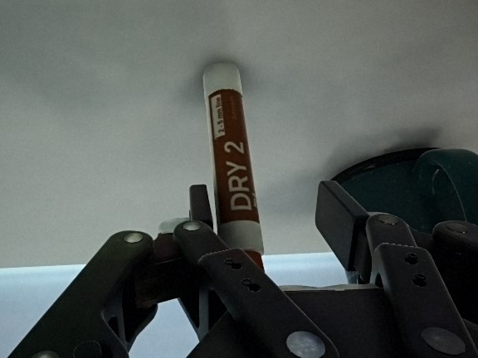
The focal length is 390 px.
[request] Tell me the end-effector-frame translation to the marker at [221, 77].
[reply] 1.5 centimeters left / 5.0 centimeters up / 2.6 centimeters forward.
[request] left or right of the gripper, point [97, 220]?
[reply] Left.
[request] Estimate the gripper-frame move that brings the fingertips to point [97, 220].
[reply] 10.9 centimeters left / 9.0 centimeters down / 16.1 centimeters forward.
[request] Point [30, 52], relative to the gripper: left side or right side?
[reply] Left.
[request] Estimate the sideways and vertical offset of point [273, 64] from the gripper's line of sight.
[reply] 1.0 centimeters right / 5.5 centimeters up.
